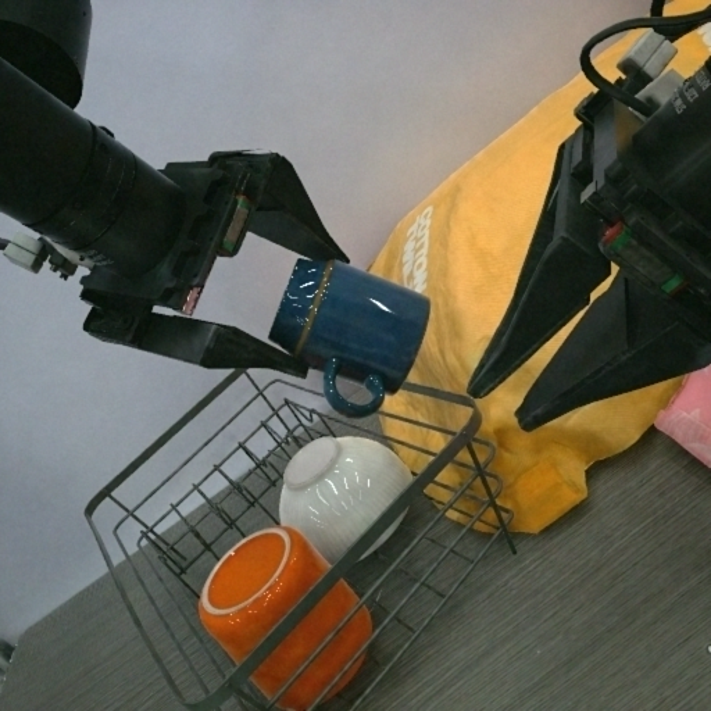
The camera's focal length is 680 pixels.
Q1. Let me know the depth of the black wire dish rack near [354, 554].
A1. 15.3 inches

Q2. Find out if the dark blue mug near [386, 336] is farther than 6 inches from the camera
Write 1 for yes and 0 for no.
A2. 1

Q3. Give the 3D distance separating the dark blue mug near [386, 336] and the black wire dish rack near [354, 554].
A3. 5.0 inches

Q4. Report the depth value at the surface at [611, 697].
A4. 14.2 inches

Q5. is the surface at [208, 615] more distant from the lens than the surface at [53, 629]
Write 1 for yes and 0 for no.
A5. 0

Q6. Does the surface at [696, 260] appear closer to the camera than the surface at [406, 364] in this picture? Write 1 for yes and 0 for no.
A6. 1

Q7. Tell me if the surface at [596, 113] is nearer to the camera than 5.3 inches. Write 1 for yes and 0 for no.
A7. 0

